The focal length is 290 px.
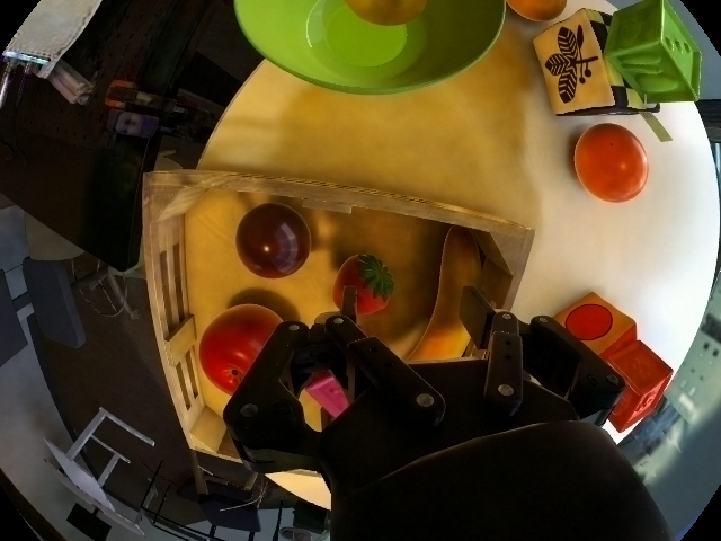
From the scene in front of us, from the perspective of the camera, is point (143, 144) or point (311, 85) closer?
point (311, 85)

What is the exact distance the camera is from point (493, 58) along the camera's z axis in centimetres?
17.7

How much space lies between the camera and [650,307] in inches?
10.39

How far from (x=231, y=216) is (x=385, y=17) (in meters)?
0.191

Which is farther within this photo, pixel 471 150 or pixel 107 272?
pixel 107 272

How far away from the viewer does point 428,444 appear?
0.064 metres

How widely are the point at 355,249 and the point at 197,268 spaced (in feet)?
0.469

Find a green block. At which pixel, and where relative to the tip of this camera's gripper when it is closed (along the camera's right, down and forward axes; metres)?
[612,62], offset (0.141, -0.158, -0.069)

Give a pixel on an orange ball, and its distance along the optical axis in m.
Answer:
(619,170), 0.147 m

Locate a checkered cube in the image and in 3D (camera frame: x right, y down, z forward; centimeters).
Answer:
(582, 33), at (15.7, -16.7, 10.9)

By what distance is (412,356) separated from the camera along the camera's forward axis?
9.53 inches

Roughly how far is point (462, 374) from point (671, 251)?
437 millimetres

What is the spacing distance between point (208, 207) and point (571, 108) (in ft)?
1.021

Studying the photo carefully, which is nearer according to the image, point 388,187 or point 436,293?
point 388,187

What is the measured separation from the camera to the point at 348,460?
0.060 metres

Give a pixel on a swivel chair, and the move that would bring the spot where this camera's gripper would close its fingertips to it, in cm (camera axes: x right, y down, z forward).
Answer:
(51,301), offset (-138.4, 11.8, 56.0)

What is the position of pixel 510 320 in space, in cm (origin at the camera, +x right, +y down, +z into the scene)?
(6.9, 2.3, 11.8)

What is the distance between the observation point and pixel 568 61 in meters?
0.138

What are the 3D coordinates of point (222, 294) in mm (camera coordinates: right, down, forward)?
(-125, 22, 240)

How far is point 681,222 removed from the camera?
0.726 feet

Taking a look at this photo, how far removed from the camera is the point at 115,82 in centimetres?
18.2

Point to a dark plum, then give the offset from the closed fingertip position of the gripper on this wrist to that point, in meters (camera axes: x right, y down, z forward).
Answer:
(282, 251), offset (-0.079, -0.029, 0.006)
